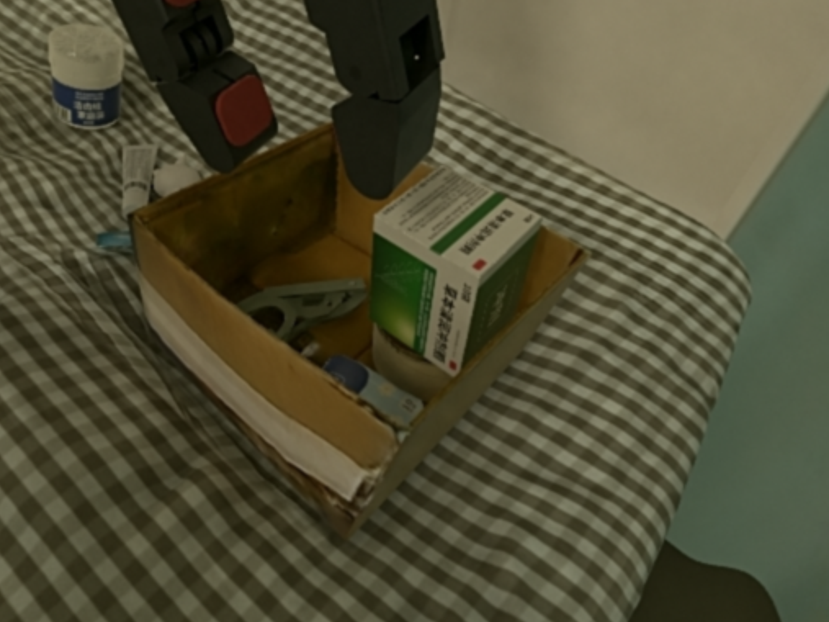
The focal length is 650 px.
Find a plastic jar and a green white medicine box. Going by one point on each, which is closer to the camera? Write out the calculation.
Plastic jar: at (97, 69), depth ≈ 59.3 cm
Green white medicine box: at (455, 292), depth ≈ 35.0 cm
Depths: 35.0 < 59.3
Closer: green white medicine box
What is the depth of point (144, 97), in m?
0.689
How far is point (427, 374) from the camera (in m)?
0.405
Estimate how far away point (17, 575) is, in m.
0.314
